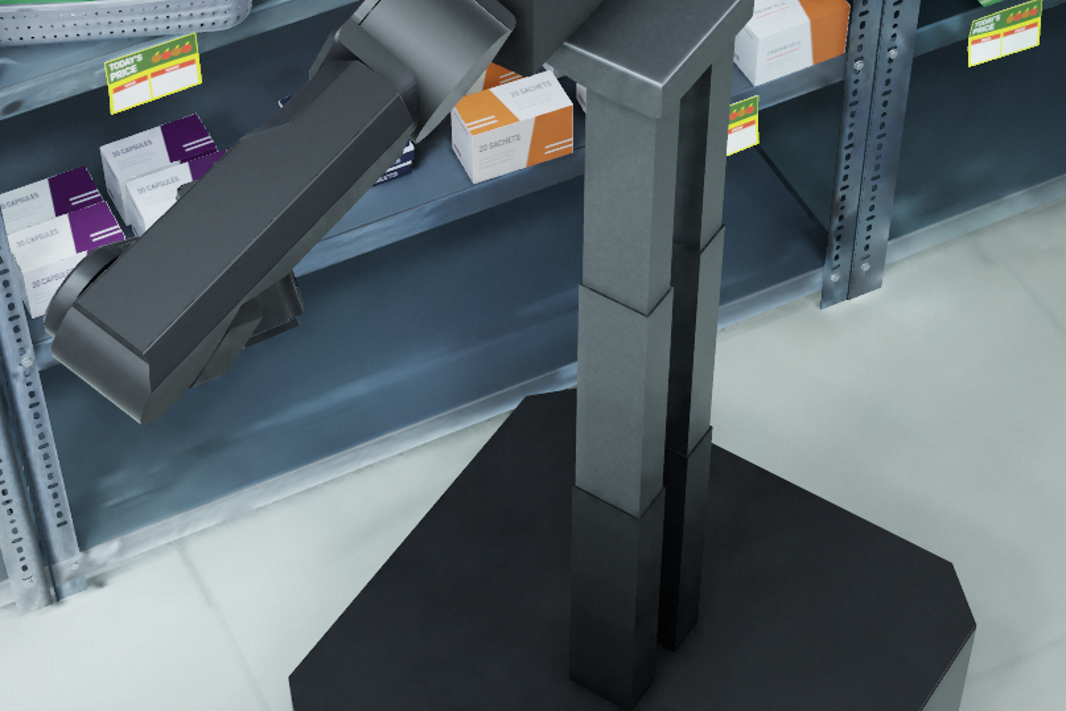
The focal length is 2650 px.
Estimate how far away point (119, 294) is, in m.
1.918
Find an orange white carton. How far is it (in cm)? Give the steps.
Pixel: (539, 118)
Opposite edges: (451, 145), (573, 107)
Size in the image = √((573 - 451)² + (145 - 107)²) = 128 px
Physical size ≈ 15.7 cm
Depth = focal length · physical size / size in the image = 2650 · 15.7 / 128 = 325.0 cm
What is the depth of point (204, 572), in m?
3.335
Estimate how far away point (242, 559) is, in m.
3.348
